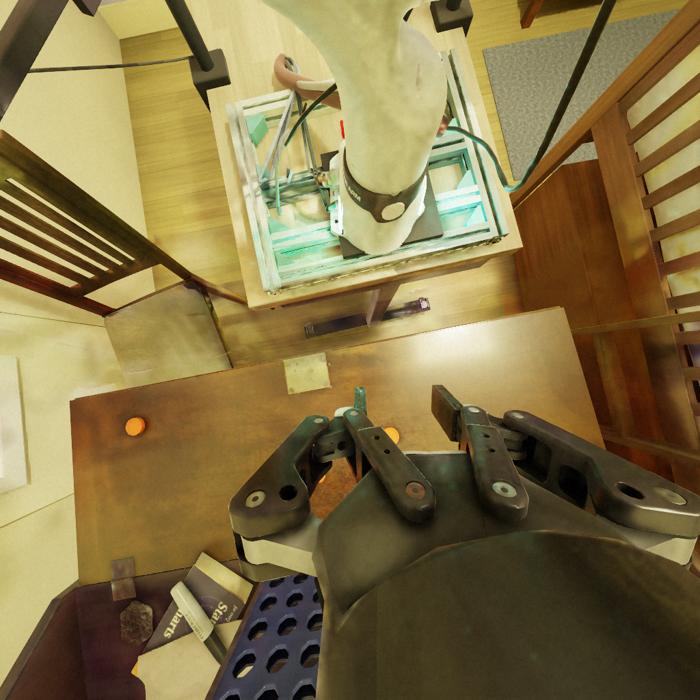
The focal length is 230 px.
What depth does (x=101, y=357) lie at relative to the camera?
3.057 feet

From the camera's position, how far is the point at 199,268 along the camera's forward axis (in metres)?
1.27

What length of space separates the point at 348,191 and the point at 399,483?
383 mm

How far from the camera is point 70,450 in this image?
0.78 metres

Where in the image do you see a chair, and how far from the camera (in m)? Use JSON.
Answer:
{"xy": [163, 340], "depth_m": 0.770}

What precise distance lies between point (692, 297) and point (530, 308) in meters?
0.57

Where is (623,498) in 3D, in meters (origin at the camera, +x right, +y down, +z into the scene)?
(0.079, 0.043, 0.065)

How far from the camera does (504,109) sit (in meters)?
1.27

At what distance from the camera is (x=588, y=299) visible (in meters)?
0.88

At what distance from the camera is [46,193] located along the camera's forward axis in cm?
48.1

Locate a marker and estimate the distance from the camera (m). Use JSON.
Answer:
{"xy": [187, 603], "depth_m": 0.353}

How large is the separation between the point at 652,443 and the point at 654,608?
1.14 meters

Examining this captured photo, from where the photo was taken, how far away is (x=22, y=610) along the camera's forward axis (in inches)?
24.47

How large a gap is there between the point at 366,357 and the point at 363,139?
0.30 meters

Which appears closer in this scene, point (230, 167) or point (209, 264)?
point (230, 167)

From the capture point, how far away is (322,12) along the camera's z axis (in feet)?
0.48

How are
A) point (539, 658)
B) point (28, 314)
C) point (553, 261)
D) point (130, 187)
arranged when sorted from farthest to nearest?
point (130, 187)
point (553, 261)
point (28, 314)
point (539, 658)

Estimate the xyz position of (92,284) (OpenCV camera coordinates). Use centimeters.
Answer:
(-79.2, -20.1, 69.6)

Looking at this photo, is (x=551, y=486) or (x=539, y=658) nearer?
(x=539, y=658)

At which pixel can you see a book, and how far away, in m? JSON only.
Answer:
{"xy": [228, 587], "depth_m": 0.371}
